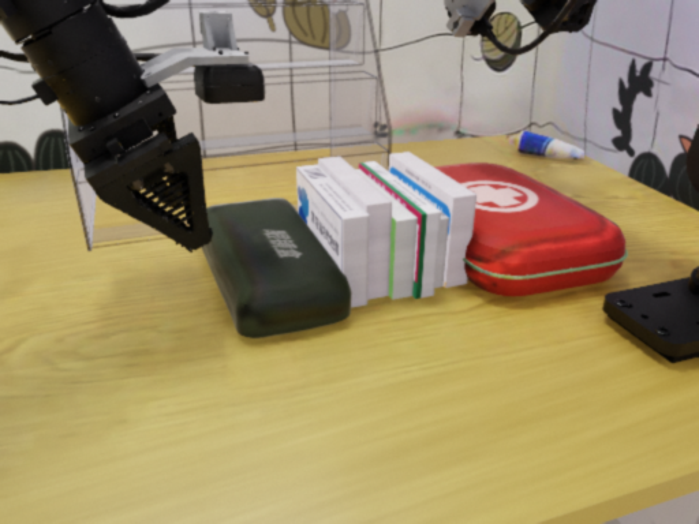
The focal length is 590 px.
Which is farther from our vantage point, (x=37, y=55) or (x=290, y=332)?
(x=290, y=332)

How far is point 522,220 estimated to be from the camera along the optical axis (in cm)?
48.7

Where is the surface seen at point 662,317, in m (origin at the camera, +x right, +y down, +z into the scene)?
(0.220, 0.039, 0.415)

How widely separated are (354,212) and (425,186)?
0.289 ft

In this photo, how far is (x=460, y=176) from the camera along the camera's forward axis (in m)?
0.582

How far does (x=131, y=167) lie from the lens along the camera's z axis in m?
0.347

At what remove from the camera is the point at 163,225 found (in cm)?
38.4

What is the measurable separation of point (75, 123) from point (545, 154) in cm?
61.6

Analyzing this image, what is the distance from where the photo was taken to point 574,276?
1.541ft

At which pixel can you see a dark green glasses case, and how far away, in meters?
(266, 265), 0.440 meters

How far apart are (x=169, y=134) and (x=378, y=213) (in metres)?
0.176

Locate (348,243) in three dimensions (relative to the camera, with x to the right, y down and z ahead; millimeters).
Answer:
(-1, -14, 433)

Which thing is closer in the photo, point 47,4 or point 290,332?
point 47,4

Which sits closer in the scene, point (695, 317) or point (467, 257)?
point (695, 317)

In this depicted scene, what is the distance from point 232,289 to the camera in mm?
429

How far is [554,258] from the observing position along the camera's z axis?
457 mm

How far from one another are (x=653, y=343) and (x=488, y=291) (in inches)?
4.87

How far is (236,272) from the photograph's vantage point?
17.16 inches
